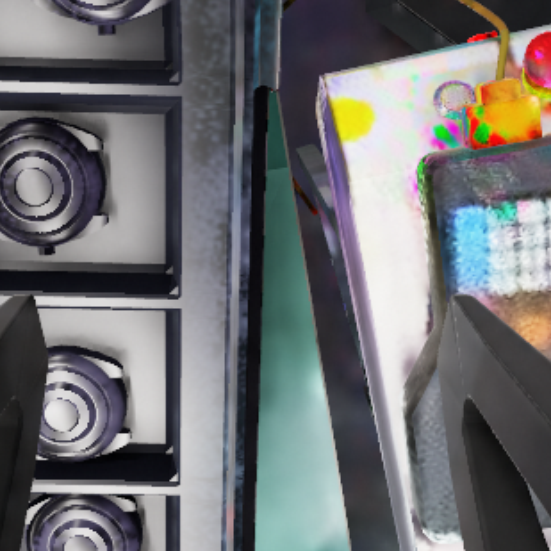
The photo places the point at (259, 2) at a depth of 23.7 cm.
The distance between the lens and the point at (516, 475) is 10.6 cm.
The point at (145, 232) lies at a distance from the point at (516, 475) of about 17.0 cm.
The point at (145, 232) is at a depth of 25.4 cm.
